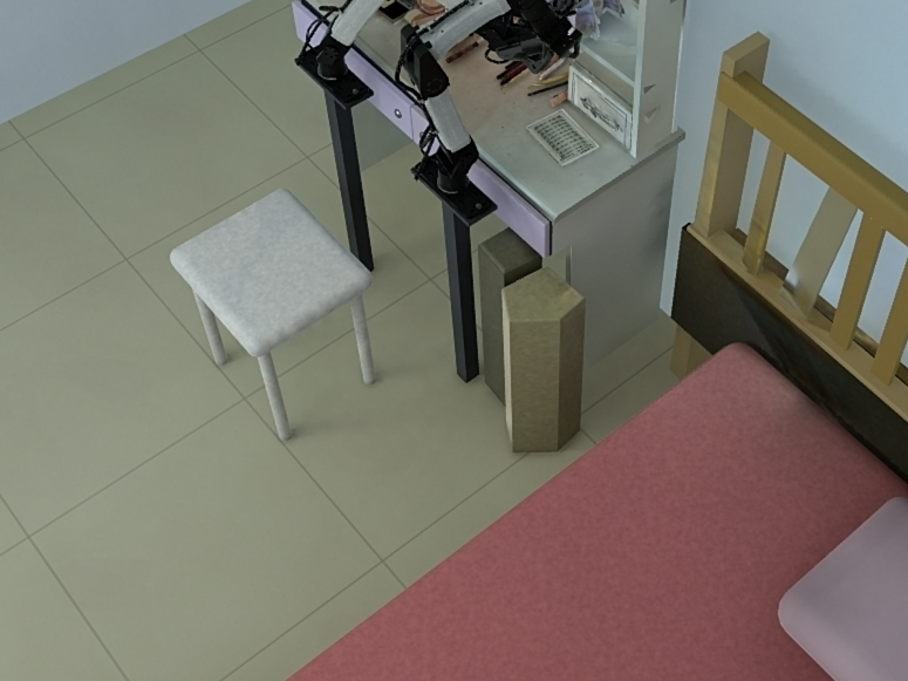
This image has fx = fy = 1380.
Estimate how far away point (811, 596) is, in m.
2.68
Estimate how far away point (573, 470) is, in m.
2.97
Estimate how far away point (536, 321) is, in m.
3.06
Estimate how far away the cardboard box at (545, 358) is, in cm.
322.6
